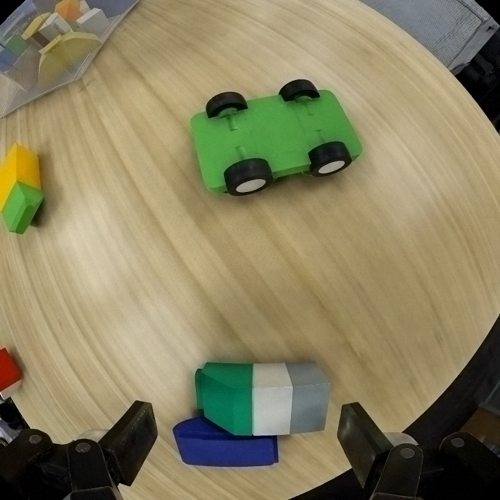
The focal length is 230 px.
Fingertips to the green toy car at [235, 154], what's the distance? About 13.4 centimeters straight-line.
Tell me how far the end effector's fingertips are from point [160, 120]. 19.6 centimeters.
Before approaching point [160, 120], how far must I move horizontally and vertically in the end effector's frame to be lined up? Move the gripper 6.5 centimeters to the left and 18.1 centimeters up.
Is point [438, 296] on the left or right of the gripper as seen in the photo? right
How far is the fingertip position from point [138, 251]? Around 11.4 centimeters to point [138, 251].
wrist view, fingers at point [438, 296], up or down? Up, in its own frame.
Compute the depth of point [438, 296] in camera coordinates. 13.0 centimeters or so.
